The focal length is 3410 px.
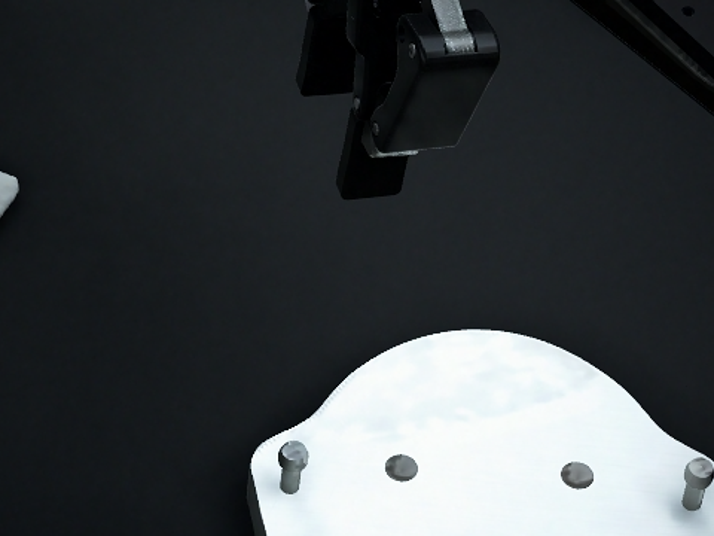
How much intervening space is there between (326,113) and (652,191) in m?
0.15

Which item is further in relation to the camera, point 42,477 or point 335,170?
point 335,170

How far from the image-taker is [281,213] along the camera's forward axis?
4.762ft

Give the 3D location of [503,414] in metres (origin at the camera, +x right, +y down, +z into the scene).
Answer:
(0.059, 0.059, 1.368)

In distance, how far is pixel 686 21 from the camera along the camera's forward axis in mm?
1535

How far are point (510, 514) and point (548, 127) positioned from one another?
0.736ft

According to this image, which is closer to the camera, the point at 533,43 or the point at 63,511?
the point at 63,511

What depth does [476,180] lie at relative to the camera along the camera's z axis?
147.2 cm

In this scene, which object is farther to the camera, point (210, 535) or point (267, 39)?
point (267, 39)

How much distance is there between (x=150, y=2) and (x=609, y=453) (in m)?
0.32

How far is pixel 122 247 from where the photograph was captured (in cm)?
143.2

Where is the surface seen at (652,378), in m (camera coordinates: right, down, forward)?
(0.122, 0.046, 1.413)

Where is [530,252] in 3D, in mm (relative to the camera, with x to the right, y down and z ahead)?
(74, -7, 1450)

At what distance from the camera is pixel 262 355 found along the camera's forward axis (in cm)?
140.3

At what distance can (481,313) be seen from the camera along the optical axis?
142.7cm

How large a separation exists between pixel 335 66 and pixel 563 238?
0.969 ft

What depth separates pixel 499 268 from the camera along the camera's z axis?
1.44 m

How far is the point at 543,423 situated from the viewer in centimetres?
136.7

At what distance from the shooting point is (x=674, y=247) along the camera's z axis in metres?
1.46

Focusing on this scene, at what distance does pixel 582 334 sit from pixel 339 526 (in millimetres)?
158

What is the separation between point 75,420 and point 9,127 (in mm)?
158
